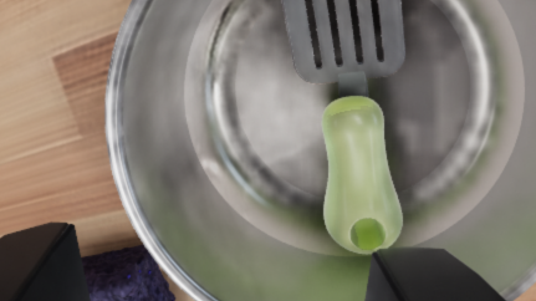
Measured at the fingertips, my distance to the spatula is 6 cm.
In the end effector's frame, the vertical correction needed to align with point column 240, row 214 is 2 cm down.
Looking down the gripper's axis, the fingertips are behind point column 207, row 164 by 6 cm.
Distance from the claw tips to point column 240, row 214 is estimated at 6 cm.
